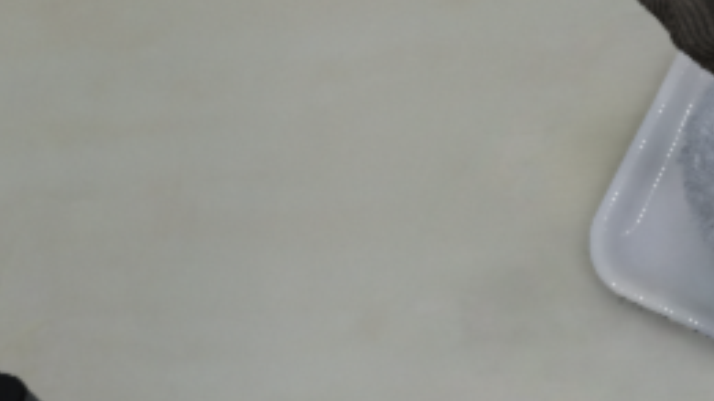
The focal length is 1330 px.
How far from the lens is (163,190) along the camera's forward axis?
78.5cm

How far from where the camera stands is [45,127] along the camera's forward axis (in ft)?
2.753

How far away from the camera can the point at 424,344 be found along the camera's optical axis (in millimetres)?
681

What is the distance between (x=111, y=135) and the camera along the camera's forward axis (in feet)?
2.671

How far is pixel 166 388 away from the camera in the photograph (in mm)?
743

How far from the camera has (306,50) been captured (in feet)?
2.526

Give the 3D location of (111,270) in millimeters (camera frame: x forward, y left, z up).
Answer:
(784, 141, -41)

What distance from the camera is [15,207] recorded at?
830mm

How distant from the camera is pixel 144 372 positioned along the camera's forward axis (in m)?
0.752

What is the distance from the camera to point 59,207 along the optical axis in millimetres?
815
